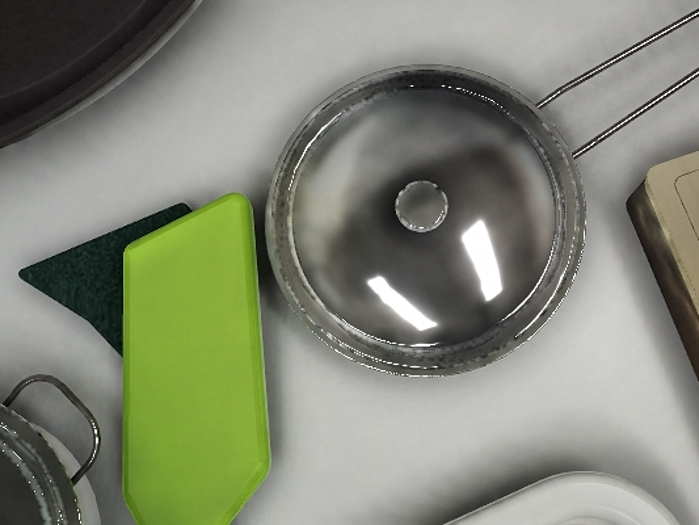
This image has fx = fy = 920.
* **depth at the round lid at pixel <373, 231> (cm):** 29
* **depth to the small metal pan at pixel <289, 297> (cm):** 29
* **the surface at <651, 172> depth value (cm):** 29
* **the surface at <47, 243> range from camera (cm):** 33
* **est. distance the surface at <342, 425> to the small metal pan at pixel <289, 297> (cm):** 5
